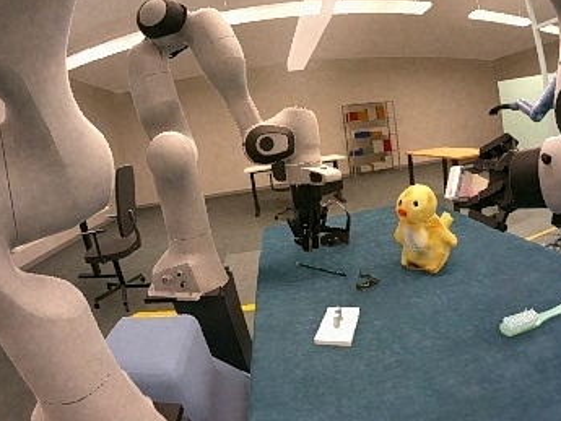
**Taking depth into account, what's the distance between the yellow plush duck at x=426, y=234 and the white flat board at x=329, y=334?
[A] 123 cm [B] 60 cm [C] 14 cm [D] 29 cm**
D

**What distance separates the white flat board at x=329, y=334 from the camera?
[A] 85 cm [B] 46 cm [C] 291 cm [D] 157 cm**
B

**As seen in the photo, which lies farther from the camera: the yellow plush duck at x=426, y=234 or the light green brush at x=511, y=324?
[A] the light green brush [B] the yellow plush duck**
B

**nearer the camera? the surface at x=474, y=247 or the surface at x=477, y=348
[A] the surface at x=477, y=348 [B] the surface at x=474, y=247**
A

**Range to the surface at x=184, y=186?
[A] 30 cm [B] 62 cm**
B

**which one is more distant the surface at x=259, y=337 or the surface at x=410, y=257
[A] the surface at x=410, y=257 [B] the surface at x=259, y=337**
A

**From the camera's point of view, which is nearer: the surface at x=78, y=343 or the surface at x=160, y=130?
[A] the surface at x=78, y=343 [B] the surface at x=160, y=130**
A

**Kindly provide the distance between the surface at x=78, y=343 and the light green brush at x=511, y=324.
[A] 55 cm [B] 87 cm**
A

